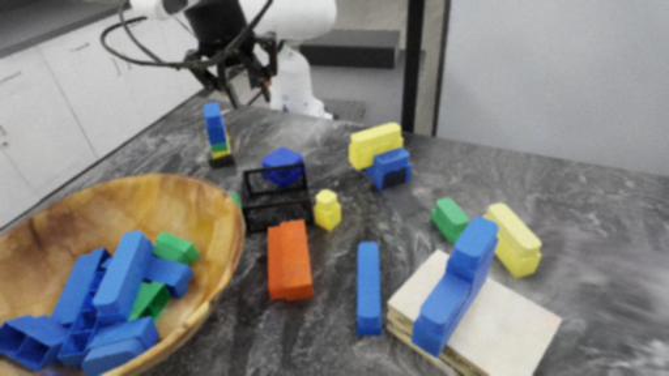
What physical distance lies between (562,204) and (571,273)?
0.15 metres

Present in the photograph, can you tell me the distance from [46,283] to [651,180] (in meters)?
0.99

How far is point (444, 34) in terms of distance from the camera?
5.454 feet

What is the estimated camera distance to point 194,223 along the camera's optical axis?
2.085 ft

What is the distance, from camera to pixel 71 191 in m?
0.77

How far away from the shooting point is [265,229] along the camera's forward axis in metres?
0.65

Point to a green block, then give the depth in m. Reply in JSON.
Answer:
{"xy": [186, 256], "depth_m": 0.586}

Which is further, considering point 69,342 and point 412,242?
point 412,242

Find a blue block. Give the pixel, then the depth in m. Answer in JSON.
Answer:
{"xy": [216, 119], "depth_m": 0.733}

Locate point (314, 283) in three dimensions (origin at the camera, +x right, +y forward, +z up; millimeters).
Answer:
(-29, 568, -139)

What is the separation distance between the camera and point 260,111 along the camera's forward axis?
0.98 metres

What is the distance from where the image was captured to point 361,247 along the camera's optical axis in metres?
0.57

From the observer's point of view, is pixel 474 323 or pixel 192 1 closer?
pixel 474 323

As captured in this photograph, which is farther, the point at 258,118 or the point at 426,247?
the point at 258,118

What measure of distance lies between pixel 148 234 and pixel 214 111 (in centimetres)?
25.4

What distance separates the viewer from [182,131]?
0.92 meters

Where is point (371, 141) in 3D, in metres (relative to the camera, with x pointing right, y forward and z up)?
(0.065, 0.685, 0.081)

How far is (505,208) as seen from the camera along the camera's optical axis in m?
0.58

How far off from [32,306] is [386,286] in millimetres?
485
